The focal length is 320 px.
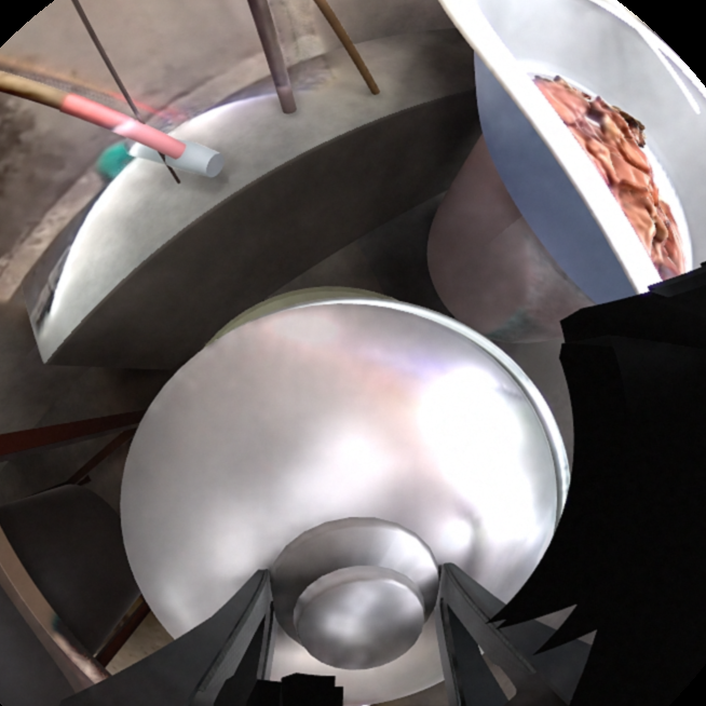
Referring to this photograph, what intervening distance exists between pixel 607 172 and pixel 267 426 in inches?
20.33

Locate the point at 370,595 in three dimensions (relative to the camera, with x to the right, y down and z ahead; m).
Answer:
(0.006, 0.063, 0.068)

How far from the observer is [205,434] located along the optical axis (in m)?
0.100

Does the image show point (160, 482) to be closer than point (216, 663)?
No

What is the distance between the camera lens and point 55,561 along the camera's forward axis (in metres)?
0.251

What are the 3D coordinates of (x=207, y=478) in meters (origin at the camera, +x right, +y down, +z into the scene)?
(-0.048, 0.041, 0.094)

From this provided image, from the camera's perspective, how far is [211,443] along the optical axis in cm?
9.8

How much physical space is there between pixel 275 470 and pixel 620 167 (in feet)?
1.794

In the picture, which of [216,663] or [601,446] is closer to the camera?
[601,446]

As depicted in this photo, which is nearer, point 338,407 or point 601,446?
point 601,446

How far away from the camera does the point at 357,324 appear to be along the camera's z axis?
0.401 feet

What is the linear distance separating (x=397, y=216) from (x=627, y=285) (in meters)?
0.731

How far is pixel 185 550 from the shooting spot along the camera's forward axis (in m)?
0.088

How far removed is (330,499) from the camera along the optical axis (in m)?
0.092

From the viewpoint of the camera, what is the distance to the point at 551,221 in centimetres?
27.0

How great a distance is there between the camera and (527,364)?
2.772ft

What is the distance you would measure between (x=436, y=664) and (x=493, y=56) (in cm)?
34.2
